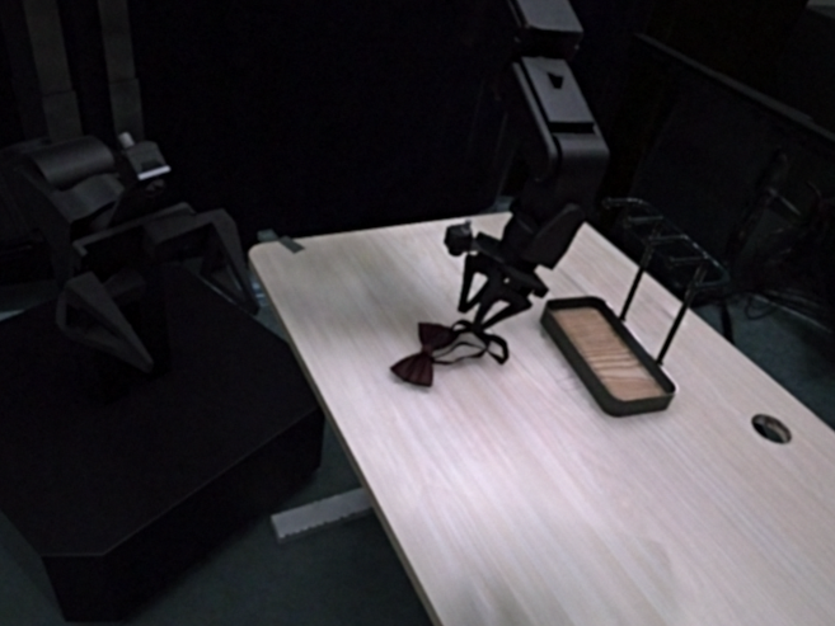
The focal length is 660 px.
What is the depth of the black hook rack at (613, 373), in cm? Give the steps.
Actual span ≈ 22.2 cm
Edges: (587, 390), (678, 228)
Span in the image = √((678 - 587)² + (390 - 228)²) = 186 px
Distance from the camera = focal length × actual span / span in the image = 660 × 22.2 / 186 = 78.8 cm
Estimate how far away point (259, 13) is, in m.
1.50
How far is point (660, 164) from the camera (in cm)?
223.4
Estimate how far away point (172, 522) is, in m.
1.11
